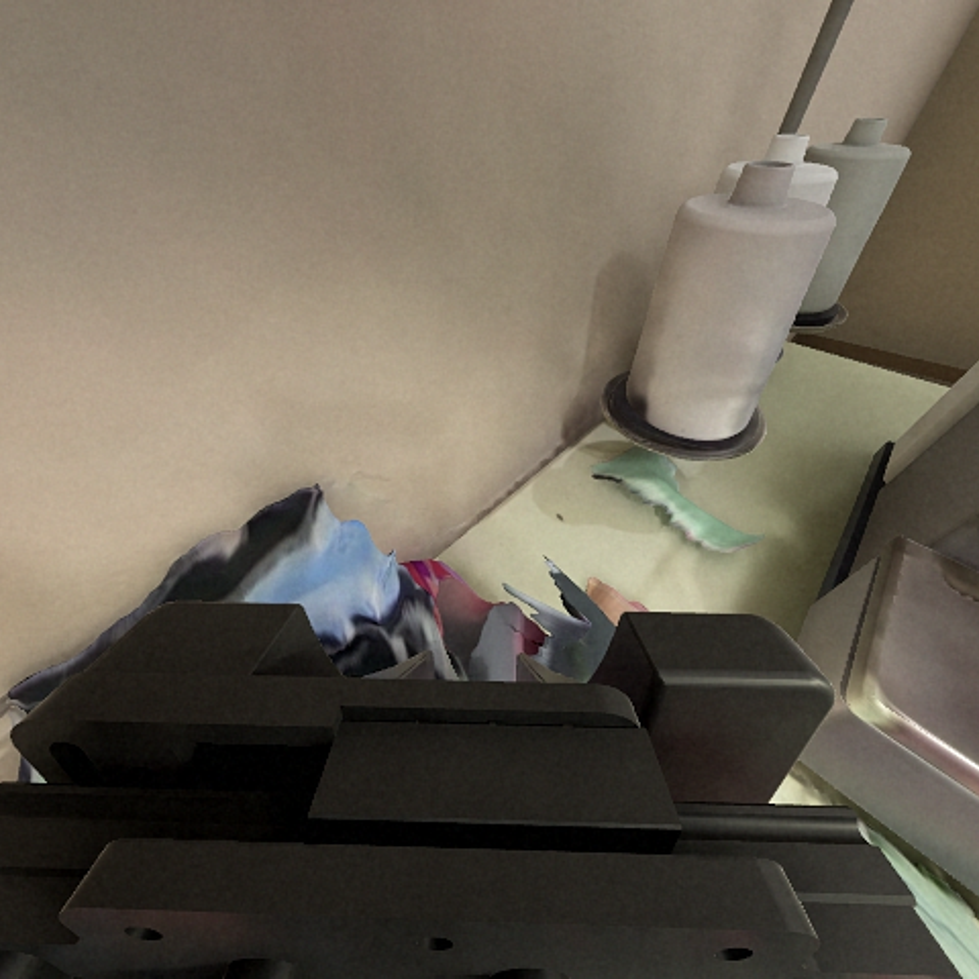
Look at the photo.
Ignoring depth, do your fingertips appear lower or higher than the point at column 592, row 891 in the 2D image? The fingertips are higher in the 2D image.
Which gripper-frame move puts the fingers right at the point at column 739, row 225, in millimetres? Should be 147 millimetres to the right, 167 millimetres up and 159 millimetres forward.
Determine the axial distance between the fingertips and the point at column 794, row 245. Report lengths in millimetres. Roughly 152 millimetres.
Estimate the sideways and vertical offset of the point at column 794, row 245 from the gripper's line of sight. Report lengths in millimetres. Shift 177 millimetres to the right and 156 millimetres up.
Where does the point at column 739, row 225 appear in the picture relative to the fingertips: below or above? The point at column 739, row 225 appears above the fingertips in the picture.
